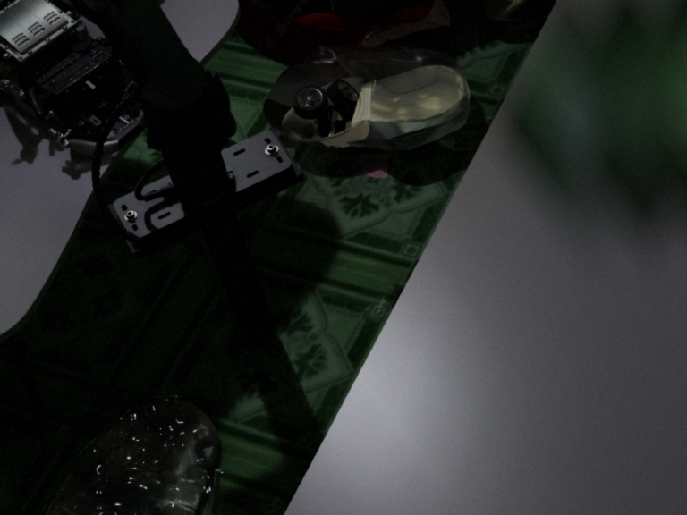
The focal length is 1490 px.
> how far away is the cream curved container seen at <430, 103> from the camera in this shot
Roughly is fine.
2.1 meters
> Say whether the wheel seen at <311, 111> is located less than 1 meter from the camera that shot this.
no
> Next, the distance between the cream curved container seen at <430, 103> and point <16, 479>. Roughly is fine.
0.7 meters
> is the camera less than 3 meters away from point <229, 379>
yes
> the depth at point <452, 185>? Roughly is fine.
2.0 meters
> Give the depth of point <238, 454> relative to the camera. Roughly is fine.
1.8 meters
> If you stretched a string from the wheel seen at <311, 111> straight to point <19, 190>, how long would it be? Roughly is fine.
0.5 meters
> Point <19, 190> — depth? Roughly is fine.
1.8 meters
